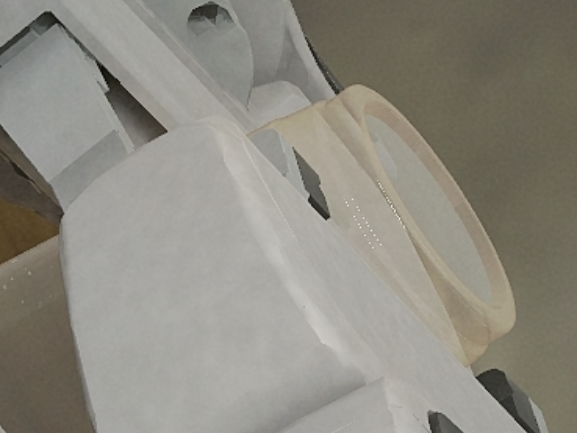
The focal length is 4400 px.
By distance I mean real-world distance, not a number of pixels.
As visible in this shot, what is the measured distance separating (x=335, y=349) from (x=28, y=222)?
513mm

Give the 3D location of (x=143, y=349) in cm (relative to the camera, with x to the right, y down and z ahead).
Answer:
(-2.6, 2.3, 77.2)

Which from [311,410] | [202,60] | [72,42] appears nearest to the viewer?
[311,410]

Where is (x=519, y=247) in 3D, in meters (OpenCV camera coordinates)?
(0.078, 0.011, 1.478)

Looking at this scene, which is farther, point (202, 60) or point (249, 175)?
point (202, 60)

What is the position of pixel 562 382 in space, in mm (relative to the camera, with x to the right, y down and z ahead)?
(95, 57, 1521)

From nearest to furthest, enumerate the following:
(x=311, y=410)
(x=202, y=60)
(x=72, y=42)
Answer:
(x=311, y=410) → (x=72, y=42) → (x=202, y=60)

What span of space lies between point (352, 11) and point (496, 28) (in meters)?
0.054

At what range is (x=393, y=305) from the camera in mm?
828

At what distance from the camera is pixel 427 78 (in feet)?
4.660

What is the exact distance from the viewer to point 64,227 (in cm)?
80.1

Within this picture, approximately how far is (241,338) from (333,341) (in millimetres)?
17

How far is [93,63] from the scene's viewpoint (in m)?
0.919

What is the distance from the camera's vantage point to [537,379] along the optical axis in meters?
1.516

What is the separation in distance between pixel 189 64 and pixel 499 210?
0.479 metres

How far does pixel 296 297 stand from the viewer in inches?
29.95

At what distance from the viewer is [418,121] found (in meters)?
1.429

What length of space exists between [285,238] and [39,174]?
0.169 metres

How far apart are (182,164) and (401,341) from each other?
5.9 centimetres

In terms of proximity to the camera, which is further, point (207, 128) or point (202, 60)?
point (202, 60)

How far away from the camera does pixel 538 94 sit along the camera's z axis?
4.730 ft

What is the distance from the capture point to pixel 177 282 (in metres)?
0.775
